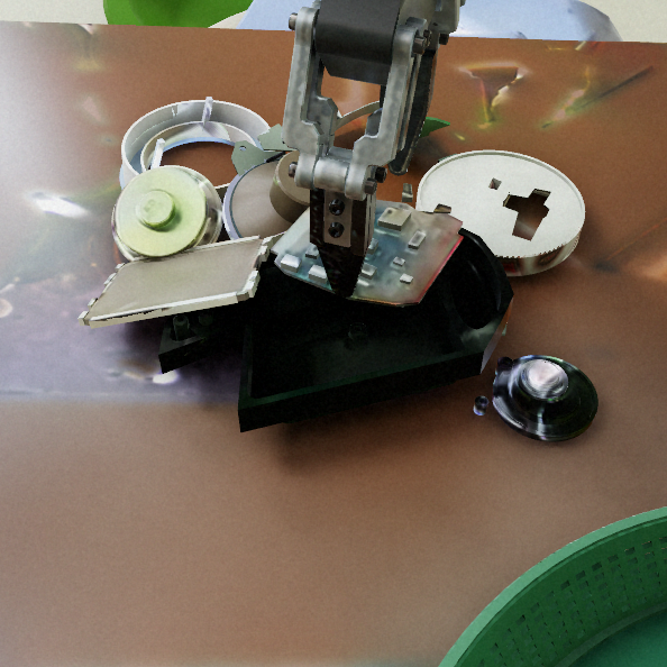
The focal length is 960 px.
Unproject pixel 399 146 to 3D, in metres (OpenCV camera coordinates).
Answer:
(0.021, -0.060, 0.308)

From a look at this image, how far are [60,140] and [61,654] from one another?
0.292m

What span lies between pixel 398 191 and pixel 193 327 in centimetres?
15.4

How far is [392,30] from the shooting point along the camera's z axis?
281 mm

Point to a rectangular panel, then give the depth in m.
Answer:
[215, 283], 0.395 m

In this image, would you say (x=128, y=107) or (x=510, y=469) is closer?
(x=510, y=469)

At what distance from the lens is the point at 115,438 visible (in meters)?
0.381

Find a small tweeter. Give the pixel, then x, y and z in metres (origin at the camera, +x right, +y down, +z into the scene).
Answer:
(545, 385), at (0.086, 0.021, 0.388)

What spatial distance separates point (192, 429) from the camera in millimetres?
385

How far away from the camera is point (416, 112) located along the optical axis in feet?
1.301

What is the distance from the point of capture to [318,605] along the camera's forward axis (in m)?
0.333

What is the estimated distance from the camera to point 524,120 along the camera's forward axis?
53.3 centimetres

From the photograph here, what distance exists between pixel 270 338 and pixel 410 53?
0.483 feet

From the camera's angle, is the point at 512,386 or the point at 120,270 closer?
the point at 512,386

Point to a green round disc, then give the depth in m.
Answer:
(166, 213), 0.436 m

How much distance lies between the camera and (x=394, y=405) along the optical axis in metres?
0.394

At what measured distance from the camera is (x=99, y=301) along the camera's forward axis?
40.7cm

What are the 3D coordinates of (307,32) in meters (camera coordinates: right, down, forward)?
(-0.008, -0.092, 0.290)

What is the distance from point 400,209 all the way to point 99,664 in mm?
217

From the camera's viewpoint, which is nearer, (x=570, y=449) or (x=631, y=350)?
(x=570, y=449)
